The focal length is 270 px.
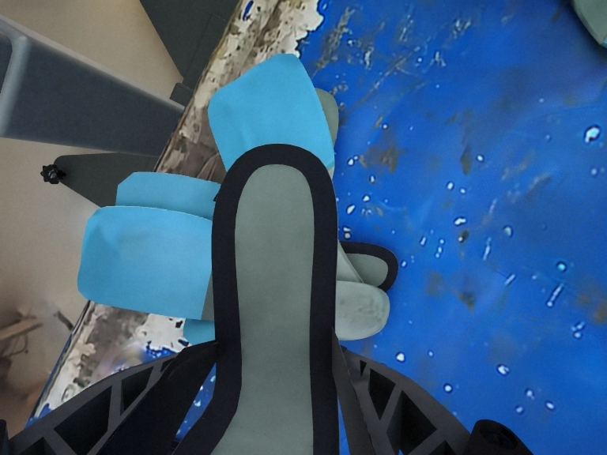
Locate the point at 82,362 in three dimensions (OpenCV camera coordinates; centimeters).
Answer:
(-25.0, 15.3, 30.5)

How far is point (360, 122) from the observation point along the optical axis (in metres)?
0.231

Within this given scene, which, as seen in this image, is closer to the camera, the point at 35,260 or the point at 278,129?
the point at 278,129

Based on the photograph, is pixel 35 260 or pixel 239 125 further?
pixel 35 260

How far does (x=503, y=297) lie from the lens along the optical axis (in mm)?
242

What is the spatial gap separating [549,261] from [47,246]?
4.778 ft

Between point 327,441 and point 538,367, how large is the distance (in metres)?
0.248

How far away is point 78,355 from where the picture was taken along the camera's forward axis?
304 mm

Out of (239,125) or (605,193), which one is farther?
(605,193)

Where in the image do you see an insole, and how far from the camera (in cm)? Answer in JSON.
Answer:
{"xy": [265, 332], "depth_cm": 11.2}

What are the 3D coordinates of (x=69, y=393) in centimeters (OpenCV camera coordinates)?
(-27.4, 19.4, 31.5)

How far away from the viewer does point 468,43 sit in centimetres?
21.3

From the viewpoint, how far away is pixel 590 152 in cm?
21.6

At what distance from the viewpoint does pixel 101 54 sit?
2.958 feet

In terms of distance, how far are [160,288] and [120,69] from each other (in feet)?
3.387

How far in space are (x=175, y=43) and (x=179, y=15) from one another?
2.96 inches

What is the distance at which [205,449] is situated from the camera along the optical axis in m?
0.125

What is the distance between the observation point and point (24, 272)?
3.542 feet
